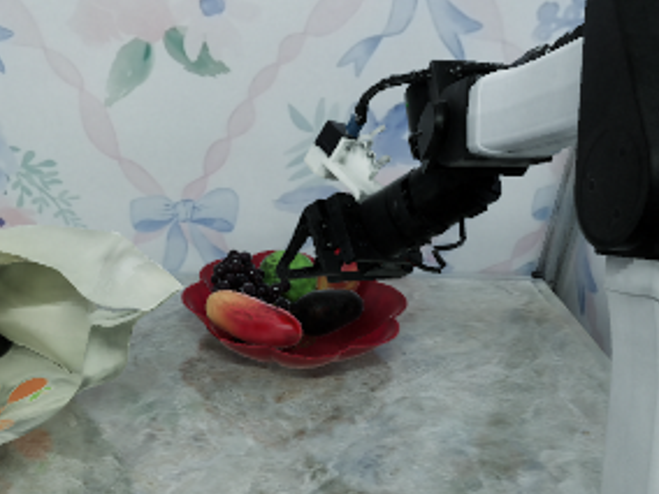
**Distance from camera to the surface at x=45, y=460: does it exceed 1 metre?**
no

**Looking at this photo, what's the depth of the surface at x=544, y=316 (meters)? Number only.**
1.096

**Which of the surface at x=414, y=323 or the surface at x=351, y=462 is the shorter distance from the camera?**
surface at x=351, y=462

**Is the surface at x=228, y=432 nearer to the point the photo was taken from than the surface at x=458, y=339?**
yes

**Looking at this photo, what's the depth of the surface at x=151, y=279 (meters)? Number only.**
0.693

